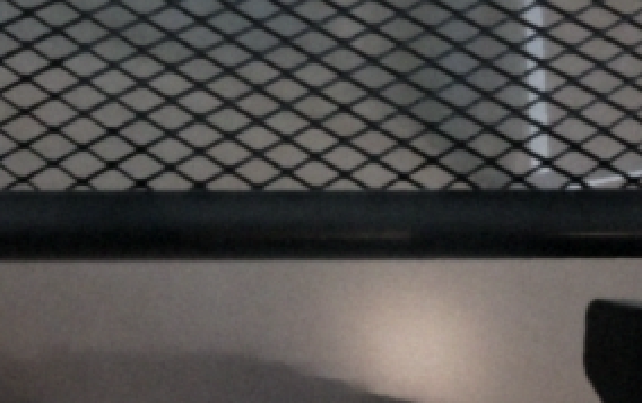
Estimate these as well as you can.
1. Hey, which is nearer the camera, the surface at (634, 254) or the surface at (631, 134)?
the surface at (634, 254)
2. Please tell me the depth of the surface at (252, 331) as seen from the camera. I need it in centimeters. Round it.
about 93 centimeters
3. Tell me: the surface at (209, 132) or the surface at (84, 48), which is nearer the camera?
the surface at (84, 48)
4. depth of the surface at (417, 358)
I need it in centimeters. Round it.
about 96 centimeters
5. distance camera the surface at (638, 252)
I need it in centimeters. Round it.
about 9 centimeters
